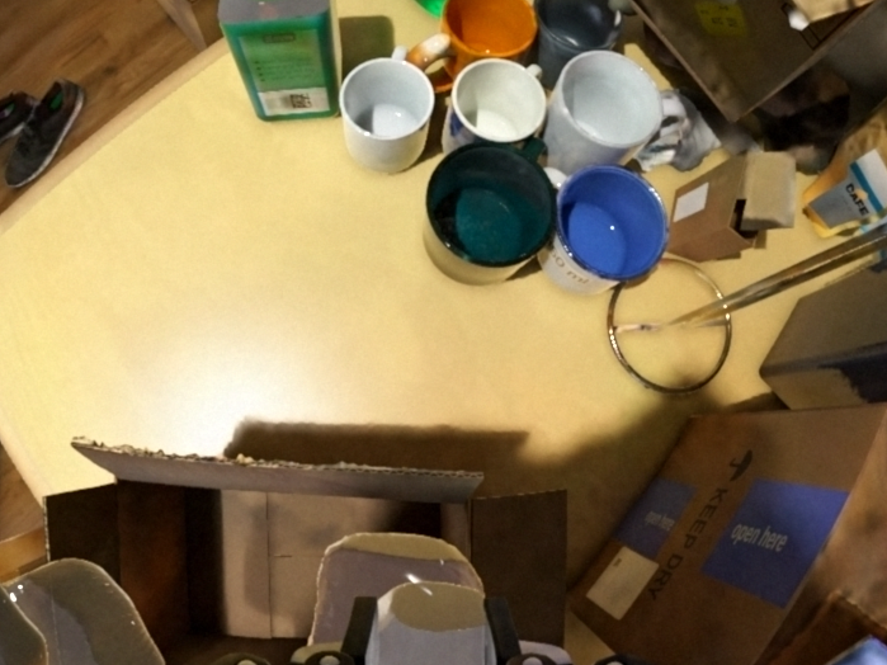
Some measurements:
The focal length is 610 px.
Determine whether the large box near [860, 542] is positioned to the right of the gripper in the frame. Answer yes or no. Yes.
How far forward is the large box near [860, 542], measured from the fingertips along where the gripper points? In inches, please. Approximately 3.4 in.
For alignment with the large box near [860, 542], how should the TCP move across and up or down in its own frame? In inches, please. Right 9.1 in and down 1.4 in.
